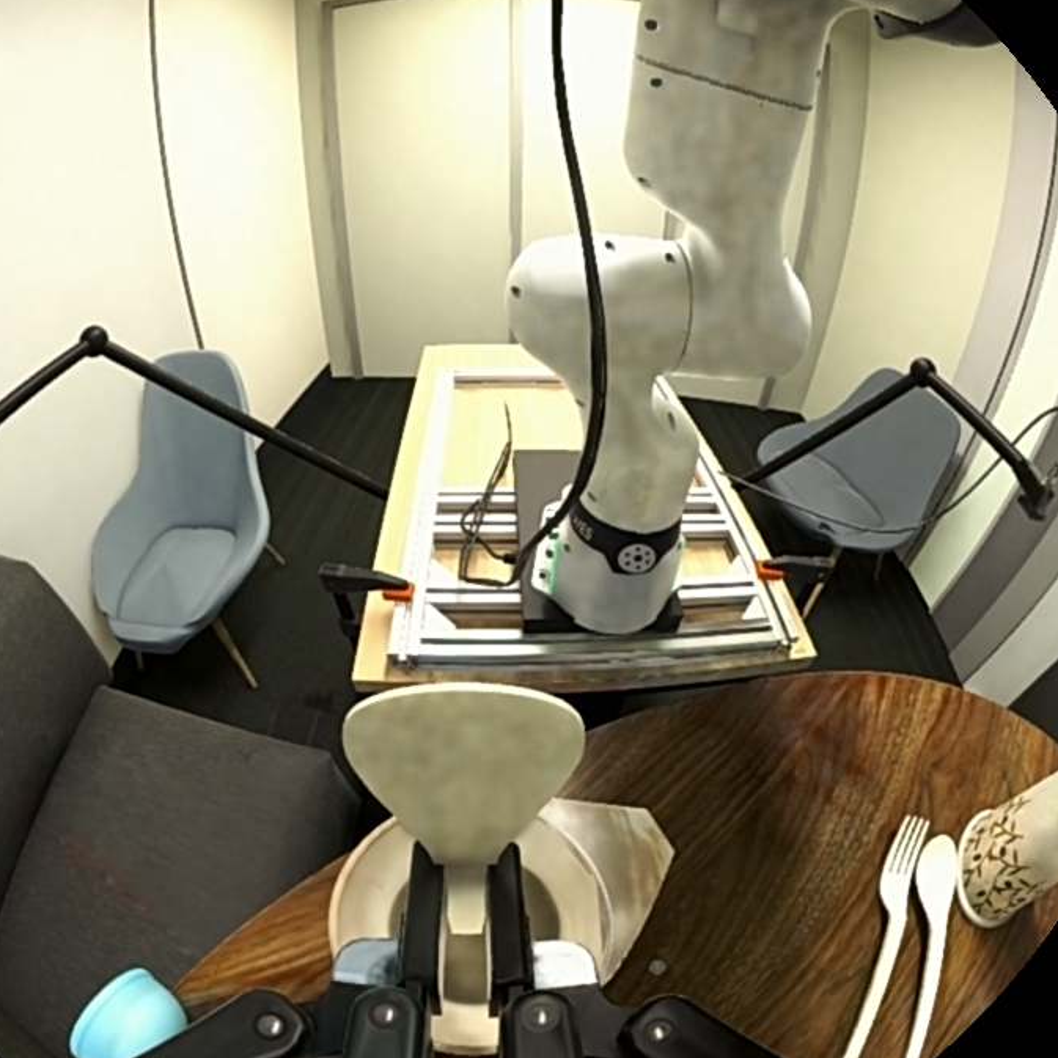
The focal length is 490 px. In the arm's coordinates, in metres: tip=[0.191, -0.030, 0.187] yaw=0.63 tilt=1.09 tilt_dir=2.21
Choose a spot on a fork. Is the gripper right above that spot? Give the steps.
Fork: pixel (887, 879)
Spot straight below the gripper: (472, 898)
Error right in the picture ≈ 0.224 m
Error up in the picture ≈ -0.041 m (as if seen from straight overhead; perspective puts the point's pixel above the landing spot)
Picture right, in the arm's axes = (cos(yaw), sin(yaw)) = (cos(0.63), sin(0.63)) = (0.808, 0.589)
Picture up, in the arm's axes = (-sin(yaw), cos(yaw)) = (-0.589, 0.808)
Move = error right × picture right + error up × picture up = 0.224 × (0.808, 0.589) + (-0.041) × (-0.589, 0.808) = (0.205, 0.099) m
New position = tip + move = (0.191, -0.030) + (0.205, 0.099) = (0.396, 0.069) m
Length of the move = √(0.205² + 0.099²) = 0.228 m
Lined up (within 0.02 m)? 0.228 ≥ 0.02, so no
